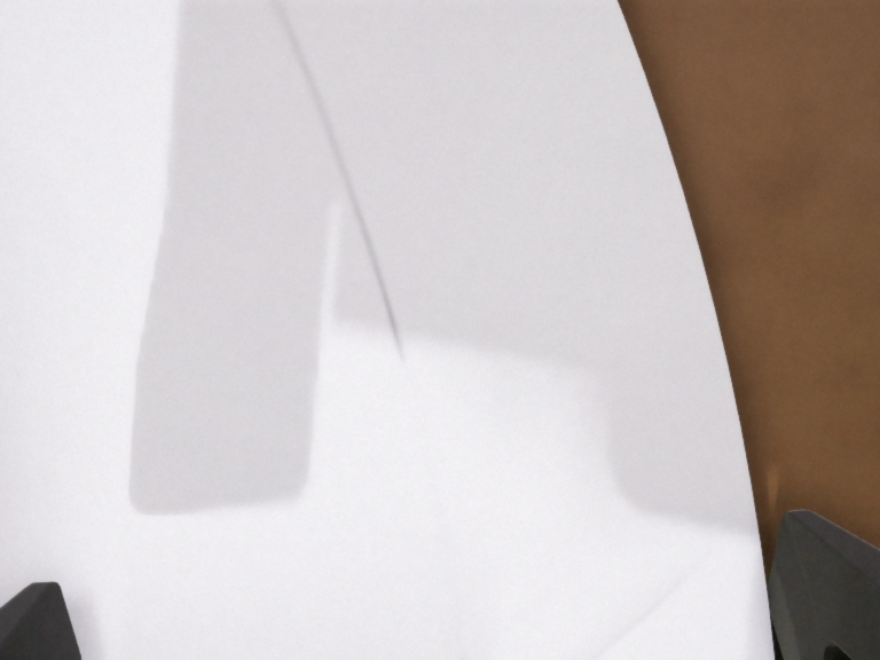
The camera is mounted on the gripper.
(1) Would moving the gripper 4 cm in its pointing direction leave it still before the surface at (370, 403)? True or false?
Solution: False.
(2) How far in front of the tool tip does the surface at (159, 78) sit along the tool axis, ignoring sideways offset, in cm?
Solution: About 4.1 cm.
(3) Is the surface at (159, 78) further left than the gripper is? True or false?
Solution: True.
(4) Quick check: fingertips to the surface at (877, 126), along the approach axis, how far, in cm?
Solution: About 2.6 cm.
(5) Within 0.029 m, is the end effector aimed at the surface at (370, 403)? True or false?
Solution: True.
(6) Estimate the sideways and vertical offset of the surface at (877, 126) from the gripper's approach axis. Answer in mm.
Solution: 55 mm right, 44 mm up.
